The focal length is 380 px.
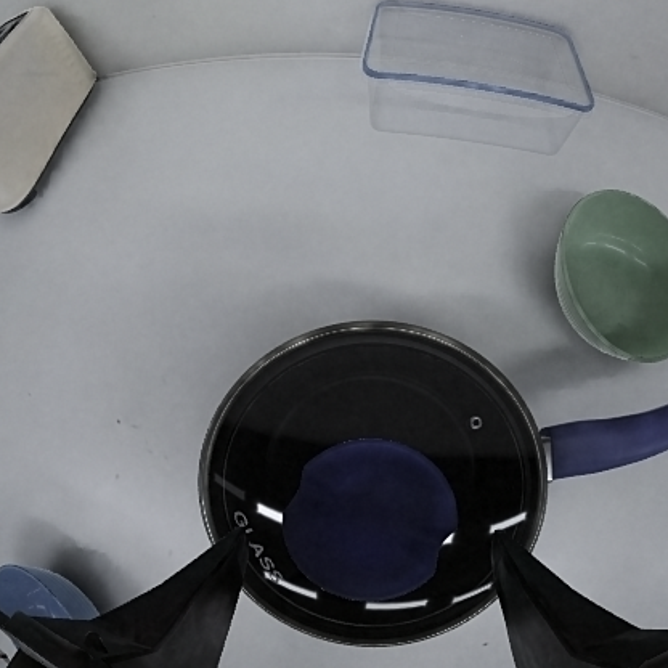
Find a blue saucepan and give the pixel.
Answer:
(574, 452)

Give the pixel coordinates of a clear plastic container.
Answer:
(474, 95)

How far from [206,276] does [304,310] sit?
8.8 cm

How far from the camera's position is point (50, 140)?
1.084 feet

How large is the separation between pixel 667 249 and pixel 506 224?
14.5 centimetres

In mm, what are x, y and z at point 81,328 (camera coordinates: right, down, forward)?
(-236, 3, 301)

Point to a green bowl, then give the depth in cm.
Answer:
(638,317), 24.0 cm

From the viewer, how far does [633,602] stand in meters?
0.196

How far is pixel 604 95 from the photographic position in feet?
0.972

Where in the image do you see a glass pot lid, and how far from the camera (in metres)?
(326, 445), 0.160 metres

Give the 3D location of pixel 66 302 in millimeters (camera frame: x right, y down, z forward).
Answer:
(-263, -20, 309)

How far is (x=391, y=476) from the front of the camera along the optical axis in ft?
0.420

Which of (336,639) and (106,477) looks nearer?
(336,639)

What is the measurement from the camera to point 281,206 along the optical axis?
0.303 metres

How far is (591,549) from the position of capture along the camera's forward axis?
0.216 meters

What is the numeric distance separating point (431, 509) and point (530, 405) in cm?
16.6

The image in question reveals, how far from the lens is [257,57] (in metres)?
0.352

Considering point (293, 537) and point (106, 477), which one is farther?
point (106, 477)

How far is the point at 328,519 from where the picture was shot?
5.04 inches

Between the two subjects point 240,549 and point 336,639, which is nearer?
point 240,549

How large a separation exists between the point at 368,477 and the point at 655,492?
27.8 centimetres
